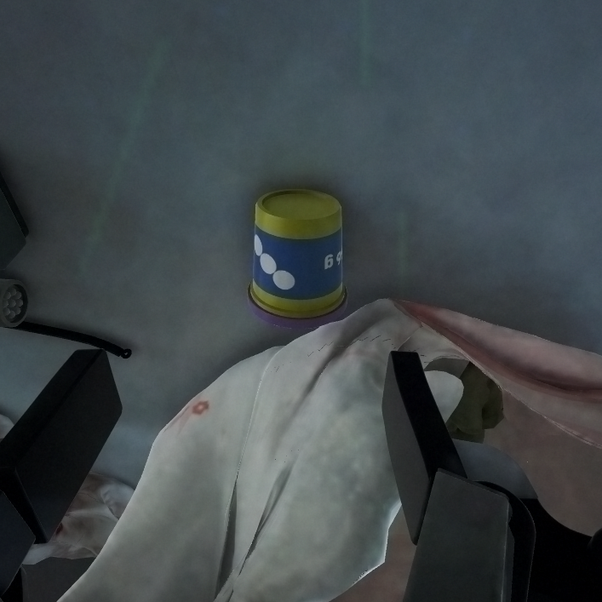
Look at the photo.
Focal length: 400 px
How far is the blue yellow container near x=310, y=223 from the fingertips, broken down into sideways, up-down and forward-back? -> right: 17 millimeters, up: 15 millimeters, forward: 68 millimeters
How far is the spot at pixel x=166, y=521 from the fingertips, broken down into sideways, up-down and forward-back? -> left: 42 millimeters, down: 90 millimeters, forward: 6 millimeters
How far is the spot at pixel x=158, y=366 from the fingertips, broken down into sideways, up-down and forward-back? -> left: 92 millimeters, down: 121 millimeters, forward: 138 millimeters
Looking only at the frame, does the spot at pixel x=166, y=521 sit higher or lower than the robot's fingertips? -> lower
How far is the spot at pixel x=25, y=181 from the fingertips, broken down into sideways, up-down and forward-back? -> left: 117 millimeters, up: 22 millimeters, forward: 103 millimeters
